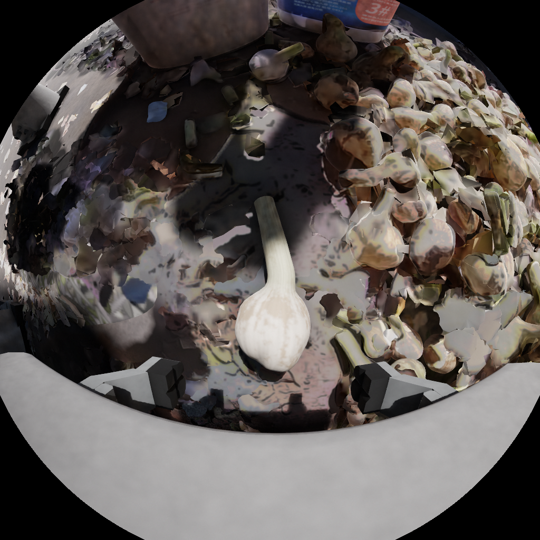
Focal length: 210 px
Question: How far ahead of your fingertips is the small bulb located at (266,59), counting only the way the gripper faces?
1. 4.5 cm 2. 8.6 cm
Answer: 2

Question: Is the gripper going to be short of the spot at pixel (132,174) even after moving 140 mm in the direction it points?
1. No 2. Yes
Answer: 1

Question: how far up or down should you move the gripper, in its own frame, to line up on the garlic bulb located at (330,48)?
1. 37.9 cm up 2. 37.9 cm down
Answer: 1

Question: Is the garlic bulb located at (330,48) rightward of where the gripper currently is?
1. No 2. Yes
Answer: 2

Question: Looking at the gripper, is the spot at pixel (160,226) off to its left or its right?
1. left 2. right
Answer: 1

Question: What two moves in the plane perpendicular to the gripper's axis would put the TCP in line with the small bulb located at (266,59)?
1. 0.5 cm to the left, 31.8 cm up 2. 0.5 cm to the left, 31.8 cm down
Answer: 1

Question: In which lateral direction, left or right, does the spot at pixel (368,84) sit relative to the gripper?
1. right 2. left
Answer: 1

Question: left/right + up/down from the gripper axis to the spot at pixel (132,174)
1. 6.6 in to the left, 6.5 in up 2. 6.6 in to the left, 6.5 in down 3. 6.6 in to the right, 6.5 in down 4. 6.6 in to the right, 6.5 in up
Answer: 1

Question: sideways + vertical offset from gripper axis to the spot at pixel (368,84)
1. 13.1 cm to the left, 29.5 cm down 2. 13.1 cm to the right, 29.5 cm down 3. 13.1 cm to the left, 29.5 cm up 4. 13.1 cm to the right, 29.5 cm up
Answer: 4

